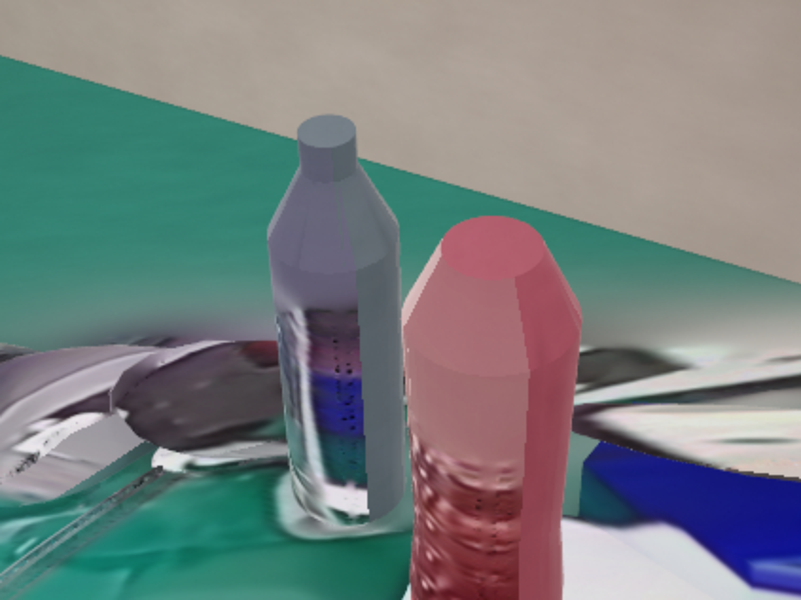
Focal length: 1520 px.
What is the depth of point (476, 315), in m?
0.580
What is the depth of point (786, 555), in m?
0.766
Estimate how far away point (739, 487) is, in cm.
80.2
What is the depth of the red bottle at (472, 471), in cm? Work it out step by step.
Physical size ~ 6.5 cm
Endpoints: (410, 471), (565, 471)
Size in pixels = 565 - 410 = 155 px
Distance from the camera = focal length * physical size / size in pixels = 1520 * 6.5 / 155 = 63.7 cm
